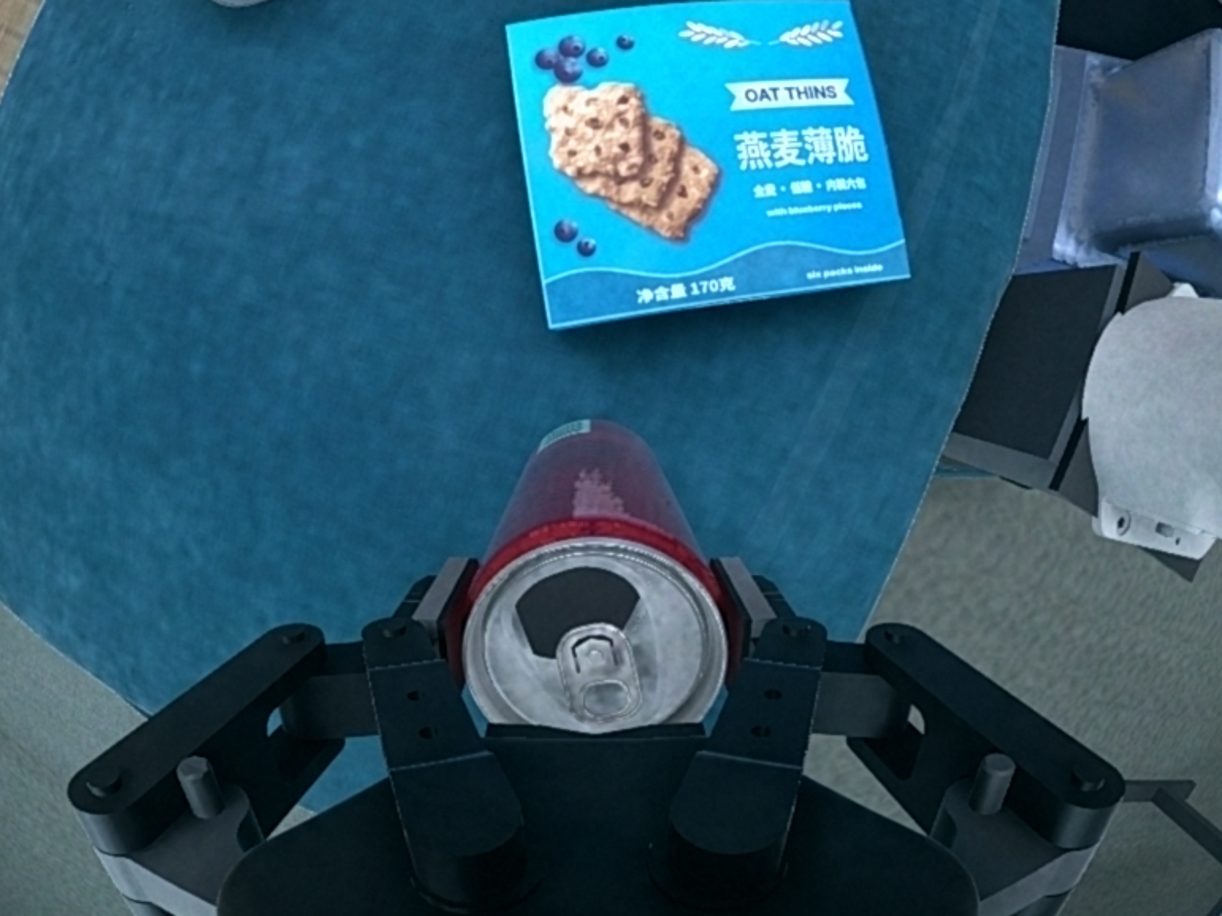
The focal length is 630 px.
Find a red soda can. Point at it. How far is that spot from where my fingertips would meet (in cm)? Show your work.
Where the fingertips would meet: at (594, 599), depth ≈ 14.7 cm
Red soda can: at (626, 631), depth ≈ 12.0 cm
Ahead = object depth − fingertip depth = 12.0 − 14.7 = -2.7 cm
Right of the fingertips ≈ 0.7 cm
Down from the fingertips ≈ -0.2 cm
Distance = √(ahead² + right² + down²) = √((-2.7)² + 0.7² + (-0.2)²) = 2.8 cm
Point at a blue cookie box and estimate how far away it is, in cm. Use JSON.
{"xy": [747, 152], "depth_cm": 24.3}
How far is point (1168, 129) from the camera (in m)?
0.331
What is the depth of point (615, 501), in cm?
13.2
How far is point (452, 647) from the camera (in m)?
0.116
